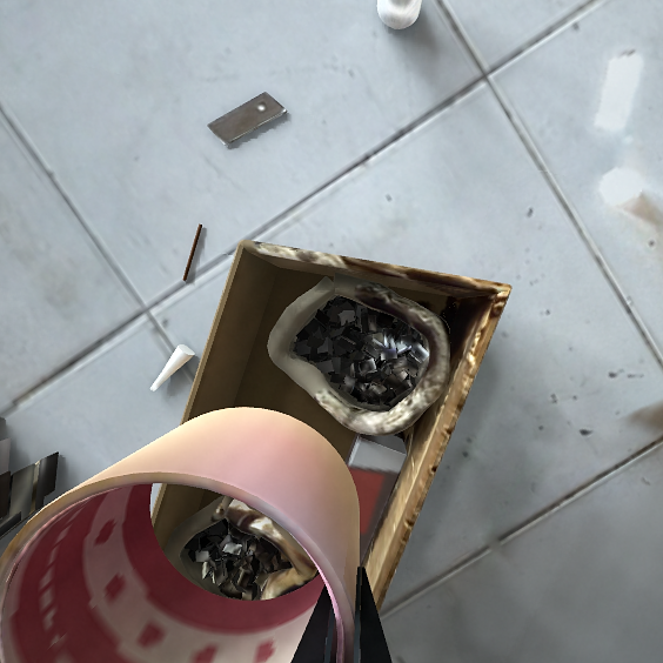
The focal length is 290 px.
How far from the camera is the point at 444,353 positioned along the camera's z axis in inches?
6.12

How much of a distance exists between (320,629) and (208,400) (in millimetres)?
134

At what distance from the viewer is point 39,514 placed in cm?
7.3

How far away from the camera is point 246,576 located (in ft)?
0.687

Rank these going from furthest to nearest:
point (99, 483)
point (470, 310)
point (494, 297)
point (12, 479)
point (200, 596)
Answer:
point (12, 479)
point (470, 310)
point (494, 297)
point (200, 596)
point (99, 483)

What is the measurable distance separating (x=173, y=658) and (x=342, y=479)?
0.076 m

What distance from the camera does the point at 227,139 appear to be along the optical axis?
0.702 feet

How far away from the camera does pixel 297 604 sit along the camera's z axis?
0.111 m

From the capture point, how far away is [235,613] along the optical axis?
116 millimetres

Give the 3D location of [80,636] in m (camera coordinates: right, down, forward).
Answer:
(-0.068, 0.086, 0.092)

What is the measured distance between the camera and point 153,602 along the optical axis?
11.0 cm

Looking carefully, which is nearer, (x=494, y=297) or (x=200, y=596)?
(x=200, y=596)

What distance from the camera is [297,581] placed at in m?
0.185

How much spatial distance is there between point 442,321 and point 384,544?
5.53 inches

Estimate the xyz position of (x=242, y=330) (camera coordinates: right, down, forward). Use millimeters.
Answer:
(-50, 0, 189)

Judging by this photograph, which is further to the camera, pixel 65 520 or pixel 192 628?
pixel 192 628

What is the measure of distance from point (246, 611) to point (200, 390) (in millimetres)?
97
